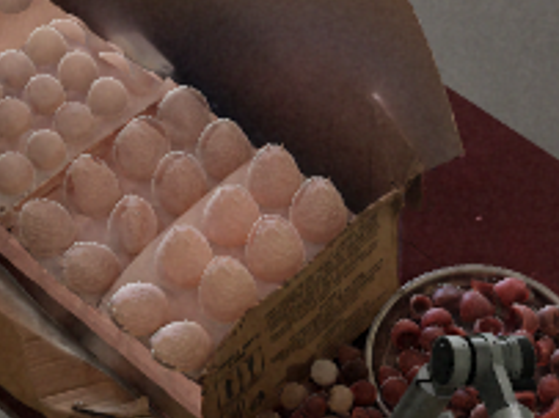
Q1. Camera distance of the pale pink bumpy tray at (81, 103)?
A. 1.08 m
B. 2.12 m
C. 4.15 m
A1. B

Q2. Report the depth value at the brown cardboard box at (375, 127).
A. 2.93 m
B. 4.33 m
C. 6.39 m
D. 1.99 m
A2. D

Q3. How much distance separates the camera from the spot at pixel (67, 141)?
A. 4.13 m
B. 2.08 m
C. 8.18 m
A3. B

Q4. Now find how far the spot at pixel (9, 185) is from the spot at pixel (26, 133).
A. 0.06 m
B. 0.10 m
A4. B

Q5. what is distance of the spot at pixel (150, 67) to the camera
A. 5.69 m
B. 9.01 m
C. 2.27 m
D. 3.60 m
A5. C

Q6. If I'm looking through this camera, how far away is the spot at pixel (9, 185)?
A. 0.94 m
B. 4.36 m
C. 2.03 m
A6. C

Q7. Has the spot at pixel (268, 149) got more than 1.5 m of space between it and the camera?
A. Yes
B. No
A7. A

